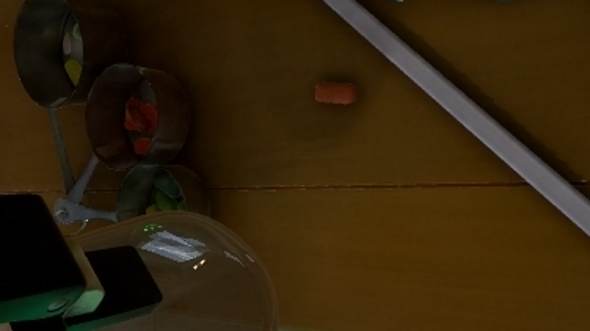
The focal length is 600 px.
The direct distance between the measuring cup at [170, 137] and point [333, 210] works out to 11.7 cm.
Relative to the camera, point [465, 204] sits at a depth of 30.1 cm.
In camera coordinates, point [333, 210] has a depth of 33.8 cm.
